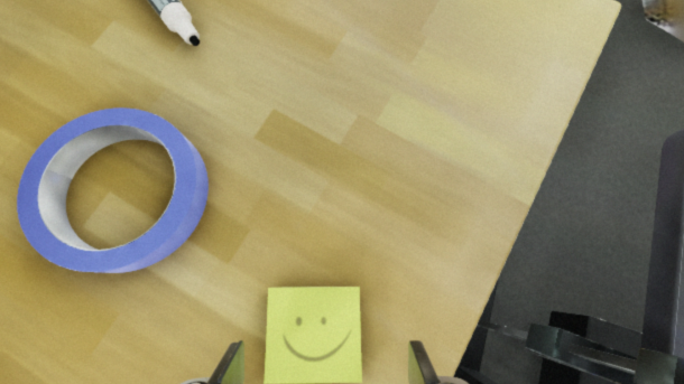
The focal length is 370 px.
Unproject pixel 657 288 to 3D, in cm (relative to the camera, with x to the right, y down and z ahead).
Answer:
(19.5, 5.9, 22.9)

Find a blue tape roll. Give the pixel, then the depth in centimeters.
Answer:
(86,139), 22.7 centimeters

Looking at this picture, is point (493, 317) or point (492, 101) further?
point (493, 317)

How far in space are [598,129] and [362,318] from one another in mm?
1096

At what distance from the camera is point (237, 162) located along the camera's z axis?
244mm

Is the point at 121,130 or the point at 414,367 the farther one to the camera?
the point at 121,130

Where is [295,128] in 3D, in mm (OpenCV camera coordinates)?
(-32, -44, 251)

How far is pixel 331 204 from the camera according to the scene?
23.9 cm

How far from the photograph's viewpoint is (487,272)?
0.231m

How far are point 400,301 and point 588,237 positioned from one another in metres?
0.945

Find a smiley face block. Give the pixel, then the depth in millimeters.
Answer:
(298,343), 202 millimeters

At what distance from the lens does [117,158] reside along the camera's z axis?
9.54 inches

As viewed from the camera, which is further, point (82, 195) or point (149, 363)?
point (82, 195)

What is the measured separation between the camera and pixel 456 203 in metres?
0.241

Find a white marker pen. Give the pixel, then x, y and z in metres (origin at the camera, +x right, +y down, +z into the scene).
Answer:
(175, 21), at (-0.115, -0.117, 0.251)

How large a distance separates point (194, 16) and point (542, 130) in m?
0.263

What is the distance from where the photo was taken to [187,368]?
0.214 m

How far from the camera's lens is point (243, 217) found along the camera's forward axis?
23.5cm

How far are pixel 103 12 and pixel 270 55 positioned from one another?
5.07 inches

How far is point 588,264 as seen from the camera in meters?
0.939
